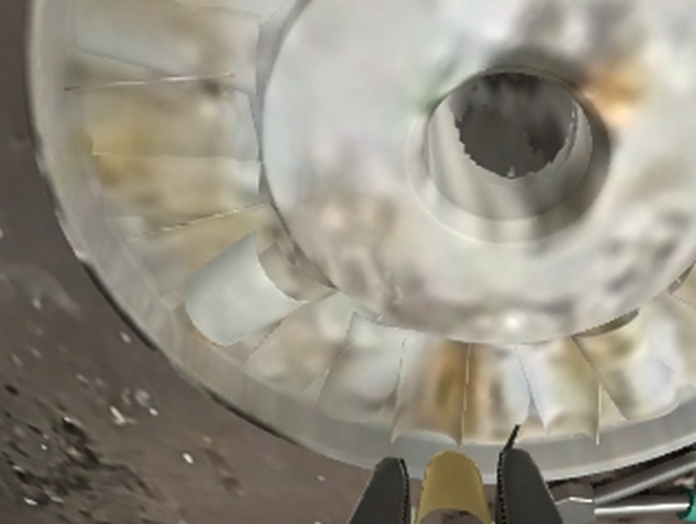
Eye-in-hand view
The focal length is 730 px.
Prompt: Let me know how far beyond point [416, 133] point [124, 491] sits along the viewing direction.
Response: about 0.217 metres

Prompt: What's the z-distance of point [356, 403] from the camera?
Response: about 0.124 metres

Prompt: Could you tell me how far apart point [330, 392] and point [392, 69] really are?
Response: about 0.061 metres

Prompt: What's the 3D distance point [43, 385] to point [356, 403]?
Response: about 0.192 metres

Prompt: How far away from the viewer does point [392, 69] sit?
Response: about 0.084 metres

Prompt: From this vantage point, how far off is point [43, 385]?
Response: about 0.270 metres

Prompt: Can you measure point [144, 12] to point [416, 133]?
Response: about 0.038 metres

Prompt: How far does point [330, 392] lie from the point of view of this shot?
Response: about 0.124 metres

